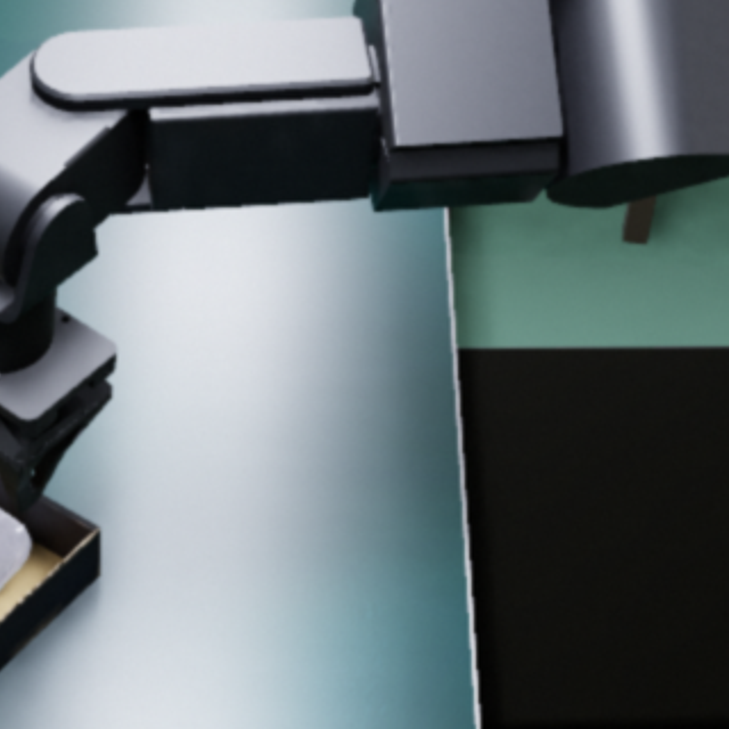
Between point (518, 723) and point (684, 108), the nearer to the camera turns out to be point (684, 108).
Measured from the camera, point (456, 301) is 8.7 feet away.
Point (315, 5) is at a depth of 5.2 feet.
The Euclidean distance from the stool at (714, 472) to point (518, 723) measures 1.0 feet.
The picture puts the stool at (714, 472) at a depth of 5.6 feet.
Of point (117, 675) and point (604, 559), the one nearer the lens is point (117, 675).
